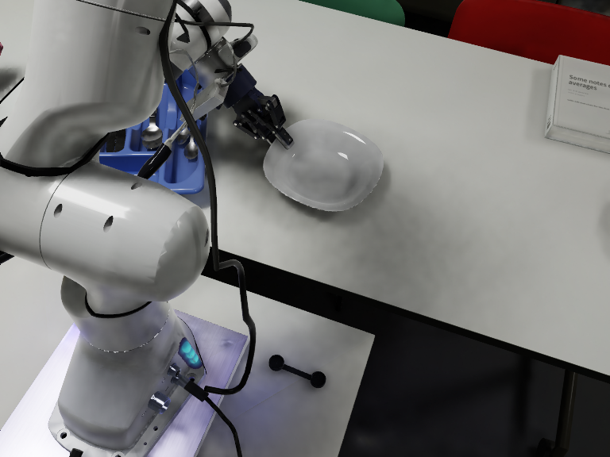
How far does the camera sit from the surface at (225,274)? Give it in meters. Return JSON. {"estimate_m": 1.772}
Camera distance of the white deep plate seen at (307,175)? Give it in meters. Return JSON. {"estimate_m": 1.059}
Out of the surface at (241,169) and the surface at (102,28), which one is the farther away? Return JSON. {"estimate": "surface at (241,169)"}
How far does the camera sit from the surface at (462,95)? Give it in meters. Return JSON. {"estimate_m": 1.221}
